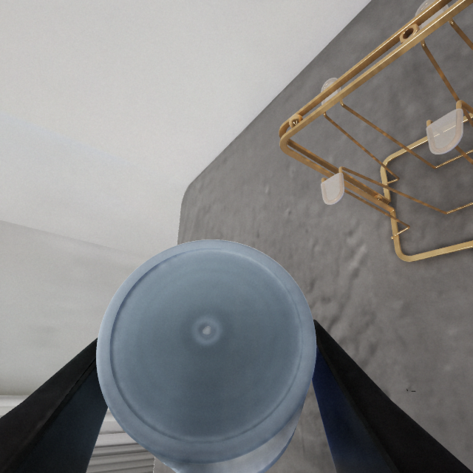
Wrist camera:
Does the gold cup holder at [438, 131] sit on the left-hand side of the gripper in this picture? (Y/N)

N.

How far must I push the gripper forward so the fingertips line up with the gold cup holder in millimetres?

106 mm.

